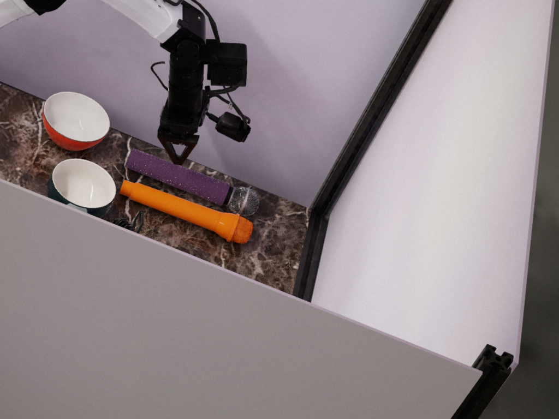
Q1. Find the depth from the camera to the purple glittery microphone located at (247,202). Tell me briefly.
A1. 3.37 metres.

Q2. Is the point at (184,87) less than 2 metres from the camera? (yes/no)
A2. No.

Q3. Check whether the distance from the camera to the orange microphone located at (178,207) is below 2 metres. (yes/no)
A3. No.

